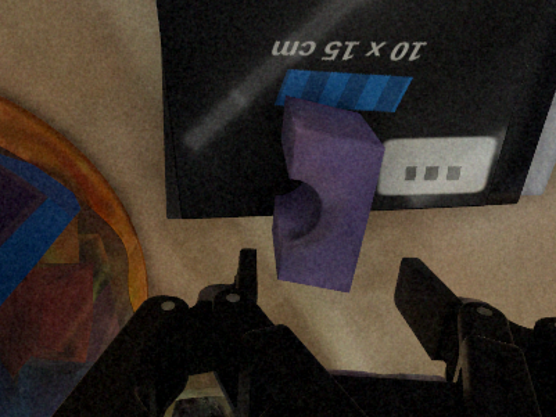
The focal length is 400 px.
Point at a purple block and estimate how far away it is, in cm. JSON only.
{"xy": [332, 147], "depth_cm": 14.4}
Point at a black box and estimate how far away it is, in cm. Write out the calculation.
Location: (418, 65)
Edge pixels: (162, 56), (529, 56)
Apparent size = 529 - 162 = 367 px
Actual size: about 15.6 cm
Depth = focal length * actual size / apparent size = 400 * 15.6 / 367 = 17.0 cm
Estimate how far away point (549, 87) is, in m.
0.194
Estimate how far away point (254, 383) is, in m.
0.094
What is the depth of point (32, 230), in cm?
19.7
